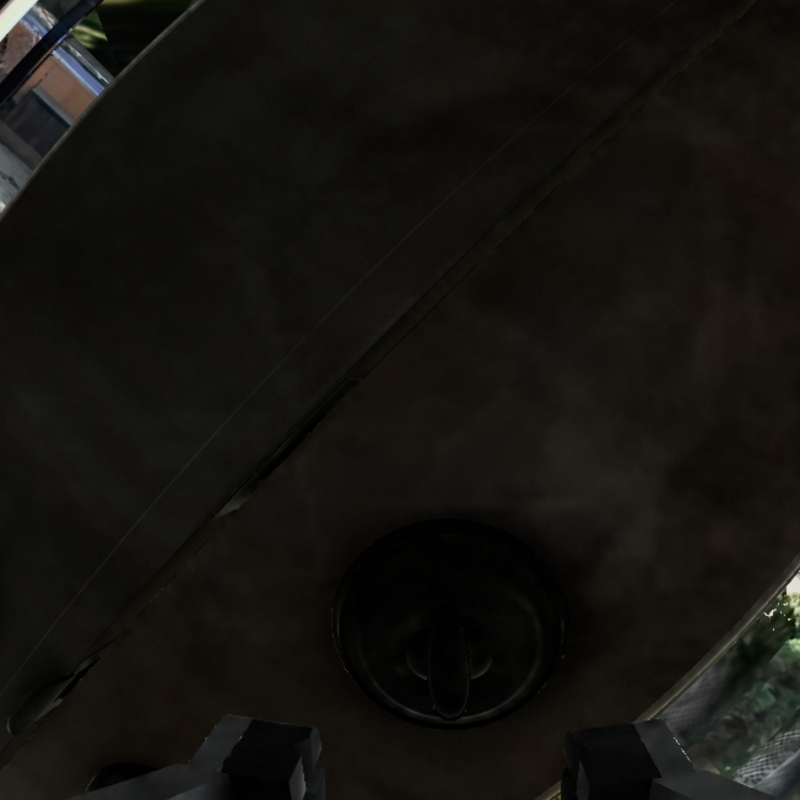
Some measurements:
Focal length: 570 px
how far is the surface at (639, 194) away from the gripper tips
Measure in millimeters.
about 139 millimetres

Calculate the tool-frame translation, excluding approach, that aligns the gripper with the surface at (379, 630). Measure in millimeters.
left 16 millimetres, up 0 millimetres

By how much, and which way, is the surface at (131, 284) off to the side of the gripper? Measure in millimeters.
left 92 millimetres

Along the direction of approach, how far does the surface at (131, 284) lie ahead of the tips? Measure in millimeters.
about 68 millimetres

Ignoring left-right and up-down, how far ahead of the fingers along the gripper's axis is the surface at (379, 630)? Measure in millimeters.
about 53 millimetres

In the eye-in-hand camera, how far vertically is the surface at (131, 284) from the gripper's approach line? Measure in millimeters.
up 89 millimetres

